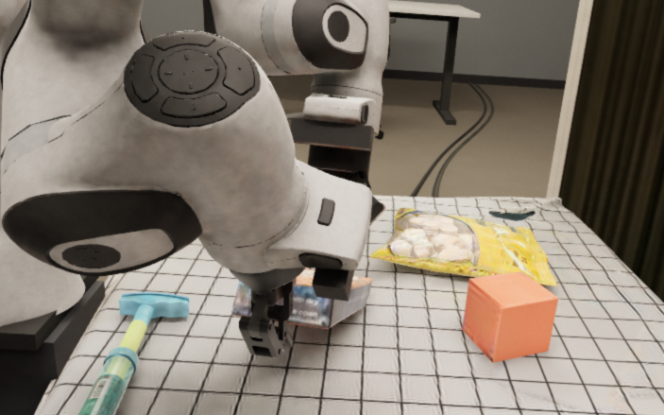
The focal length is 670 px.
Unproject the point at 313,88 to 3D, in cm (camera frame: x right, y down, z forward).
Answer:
(-2.1, -14.1, 80.6)

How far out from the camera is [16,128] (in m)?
0.41

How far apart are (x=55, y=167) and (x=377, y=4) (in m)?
0.50

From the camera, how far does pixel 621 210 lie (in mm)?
1405

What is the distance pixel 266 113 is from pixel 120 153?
0.269ft

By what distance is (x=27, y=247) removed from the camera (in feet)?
1.34

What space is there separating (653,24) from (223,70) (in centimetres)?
118.2

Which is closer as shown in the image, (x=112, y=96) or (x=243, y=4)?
(x=112, y=96)

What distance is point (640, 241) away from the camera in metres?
1.36

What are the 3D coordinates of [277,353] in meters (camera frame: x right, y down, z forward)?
(-0.047, 0.125, 0.583)

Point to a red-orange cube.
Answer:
[521, 319]

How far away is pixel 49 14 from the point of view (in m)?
0.42

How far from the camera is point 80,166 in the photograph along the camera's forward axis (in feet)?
1.26

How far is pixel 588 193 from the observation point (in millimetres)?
1492

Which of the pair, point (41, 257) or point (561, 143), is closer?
point (41, 257)

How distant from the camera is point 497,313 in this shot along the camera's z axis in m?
0.68

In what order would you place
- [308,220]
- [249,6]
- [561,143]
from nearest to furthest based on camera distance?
[308,220]
[249,6]
[561,143]

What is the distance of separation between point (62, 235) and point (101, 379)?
25.8cm
